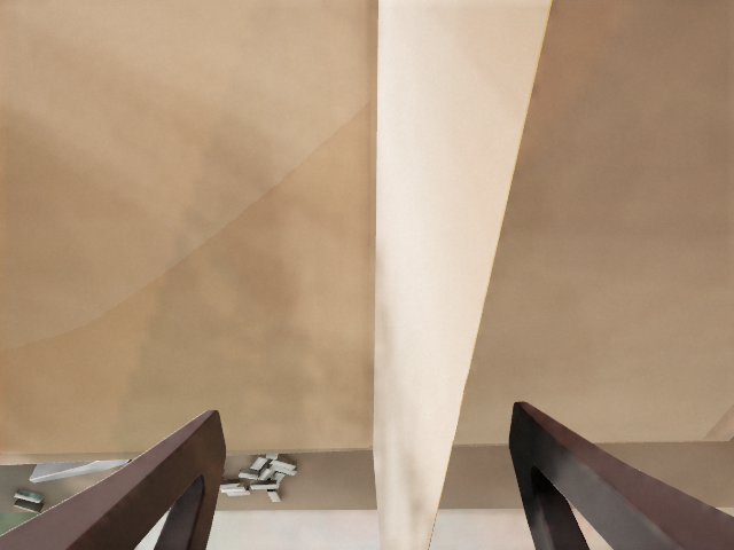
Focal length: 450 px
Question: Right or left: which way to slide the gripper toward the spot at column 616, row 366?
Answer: right

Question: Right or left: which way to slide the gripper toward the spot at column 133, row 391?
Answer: left

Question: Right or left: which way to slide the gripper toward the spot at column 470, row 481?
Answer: right

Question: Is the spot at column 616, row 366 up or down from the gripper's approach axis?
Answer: down

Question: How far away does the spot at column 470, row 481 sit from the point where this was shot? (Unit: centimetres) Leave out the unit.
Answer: 48.0

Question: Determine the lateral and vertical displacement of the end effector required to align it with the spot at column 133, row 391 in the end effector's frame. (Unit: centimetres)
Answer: left: 15.3, down: 11.3

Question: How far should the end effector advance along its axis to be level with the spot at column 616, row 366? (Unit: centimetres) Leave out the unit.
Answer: 15.5

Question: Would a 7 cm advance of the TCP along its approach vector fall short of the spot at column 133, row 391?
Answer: yes

